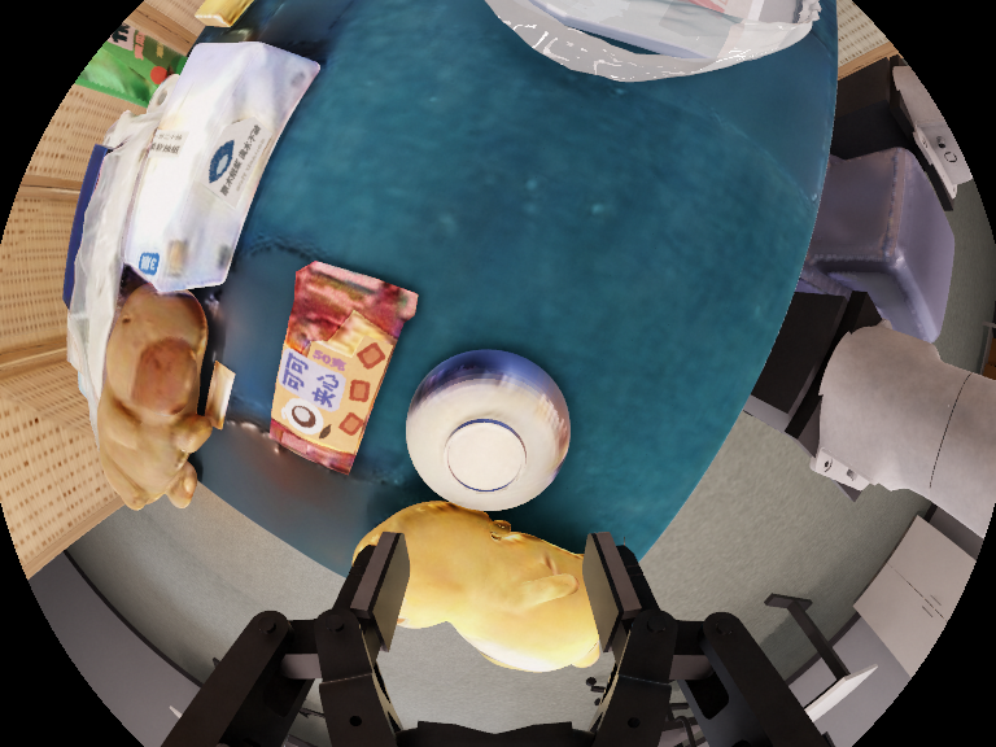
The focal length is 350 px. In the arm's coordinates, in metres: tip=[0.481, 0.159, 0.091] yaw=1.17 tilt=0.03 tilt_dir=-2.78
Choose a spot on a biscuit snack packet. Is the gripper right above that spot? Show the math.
Biscuit snack packet: at (331, 414)
Going straight down, the gripper lands at: (500, 436)
Error right in the image ≈ -0.126 m
Error up in the image ≈ 0.001 m
Image right, in the arm's axes = (cos(yaw), sin(yaw)) = (cos(1.17), sin(1.17)) = (0.390, 0.921)
Image up, in the arm's axes = (-sin(yaw), cos(yaw)) = (-0.921, 0.390)
Move = error right × image right + error up × image up = -0.126 × (0.390, 0.921) + 0.001 × (-0.921, 0.390) = (-0.050, -0.116) m
Goal = tip + move = (0.481, 0.159) + (-0.050, -0.116) = (0.431, 0.043) m
Distance to move = √((-0.050)² + (-0.116)²) = 0.126 m
Lined up (within 0.02 m)? 0.126 ≥ 0.02, so no
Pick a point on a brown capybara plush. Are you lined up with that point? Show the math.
Brown capybara plush: at (129, 424)
Going straight down, the gripper lands at: (500, 436)
Error right in the image ≈ -0.301 m
Error up in the image ≈ 0.007 m
Image right, in the arm's axes = (cos(yaw), sin(yaw)) = (cos(1.17), sin(1.17)) = (0.390, 0.921)
Image up, in the arm's axes = (-sin(yaw), cos(yaw)) = (-0.921, 0.390)
Move = error right × image right + error up × image up = -0.301 × (0.390, 0.921) + 0.007 × (-0.921, 0.390) = (-0.124, -0.274) m
Goal = tip + move = (0.481, 0.159) + (-0.124, -0.274) = (0.357, -0.115) m
Distance to move = √((-0.124)² + (-0.274)²) = 0.301 m
Lined up (within 0.02 m)? 0.301 ≥ 0.02, so no
